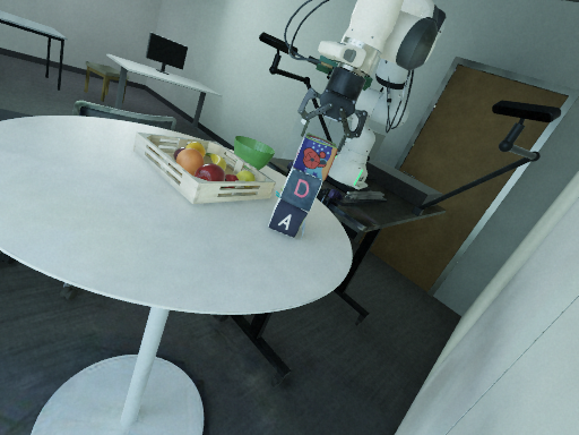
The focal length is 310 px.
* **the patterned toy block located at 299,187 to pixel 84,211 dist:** 43cm.
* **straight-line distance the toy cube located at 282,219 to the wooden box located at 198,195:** 21cm.
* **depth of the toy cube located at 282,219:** 76cm.
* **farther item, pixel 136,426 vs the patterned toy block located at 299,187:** Pixel 136,426.
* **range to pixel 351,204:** 127cm.
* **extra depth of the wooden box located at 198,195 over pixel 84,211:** 18cm.
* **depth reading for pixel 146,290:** 45cm.
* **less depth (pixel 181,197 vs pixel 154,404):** Pixel 181,197.
